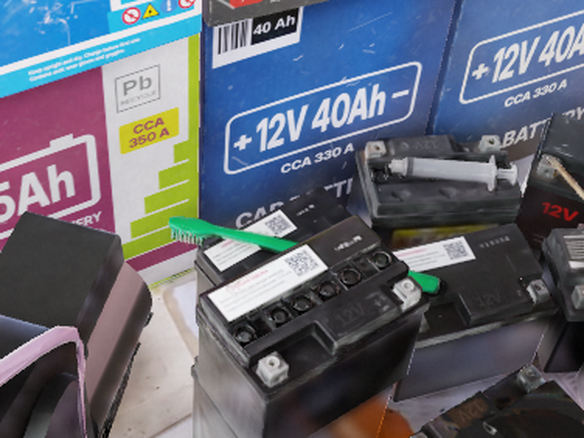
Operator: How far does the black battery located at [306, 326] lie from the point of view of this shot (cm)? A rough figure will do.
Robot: 55
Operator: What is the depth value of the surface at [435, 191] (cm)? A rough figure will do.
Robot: 77
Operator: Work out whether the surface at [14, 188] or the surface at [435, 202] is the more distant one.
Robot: surface at [435, 202]
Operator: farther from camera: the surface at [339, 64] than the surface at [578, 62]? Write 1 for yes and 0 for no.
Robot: 0
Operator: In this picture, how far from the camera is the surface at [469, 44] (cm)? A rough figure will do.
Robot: 78
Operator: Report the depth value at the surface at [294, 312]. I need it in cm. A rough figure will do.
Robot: 56
